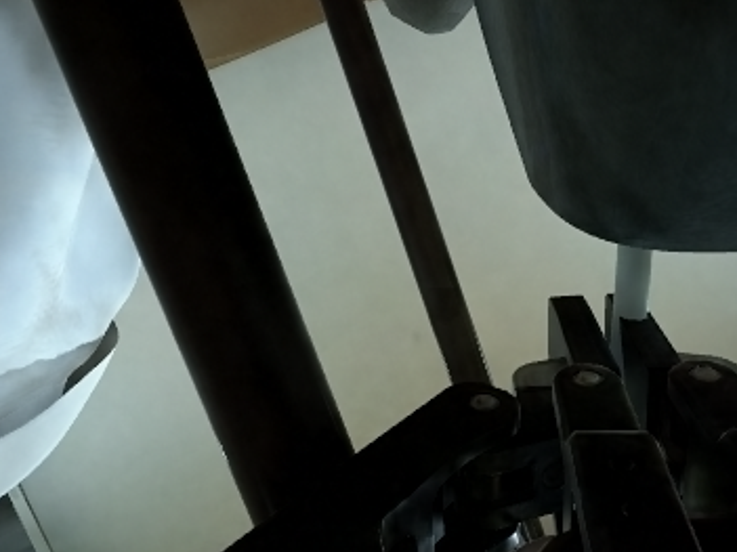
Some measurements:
How much more remote from the camera is the spot at 318,85 than the spot at 626,145 (centimeters)? No need to be exact. Number only.
190

Between the clothes rack near 284,410 and the spot at 406,57, how far is it (centimeters)? No need to be exact. Number only.
191

The spot at 574,82 — depth (centimeters)? No need to be exact. Number only.
9

Does the clothes rack near 284,410 fall at a range of less than 7.7 centimetres from the camera?
no

